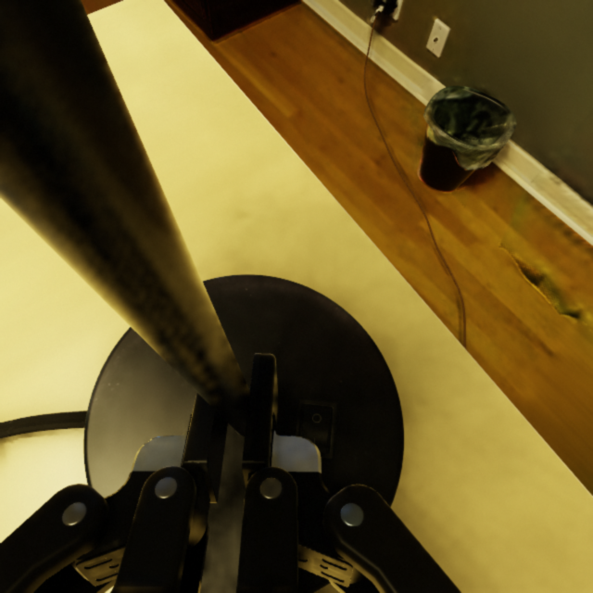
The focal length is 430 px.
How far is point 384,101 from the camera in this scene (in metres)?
1.715

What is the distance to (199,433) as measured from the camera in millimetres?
109

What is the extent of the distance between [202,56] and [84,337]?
19.5cm

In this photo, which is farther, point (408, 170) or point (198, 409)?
point (408, 170)

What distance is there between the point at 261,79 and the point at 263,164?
170.0cm

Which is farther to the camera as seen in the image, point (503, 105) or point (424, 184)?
point (424, 184)

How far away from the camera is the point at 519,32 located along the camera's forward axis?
130.7cm

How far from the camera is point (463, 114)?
1.415 metres

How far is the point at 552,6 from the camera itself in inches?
47.02

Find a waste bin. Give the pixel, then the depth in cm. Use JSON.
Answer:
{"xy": [453, 123], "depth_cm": 145.2}

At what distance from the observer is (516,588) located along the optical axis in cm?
17.0

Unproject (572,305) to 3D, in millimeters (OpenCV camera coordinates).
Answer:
(906, 29, 1400)

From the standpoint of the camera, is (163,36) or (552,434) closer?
(163,36)

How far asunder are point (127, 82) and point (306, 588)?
28.5cm

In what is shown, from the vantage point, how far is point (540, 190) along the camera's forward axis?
5.028ft

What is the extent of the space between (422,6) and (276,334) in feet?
5.823

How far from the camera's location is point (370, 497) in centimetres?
9.3

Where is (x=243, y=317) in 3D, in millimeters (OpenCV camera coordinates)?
(-22, 9, 175)

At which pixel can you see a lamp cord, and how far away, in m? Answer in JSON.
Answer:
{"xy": [39, 423], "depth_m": 0.176}
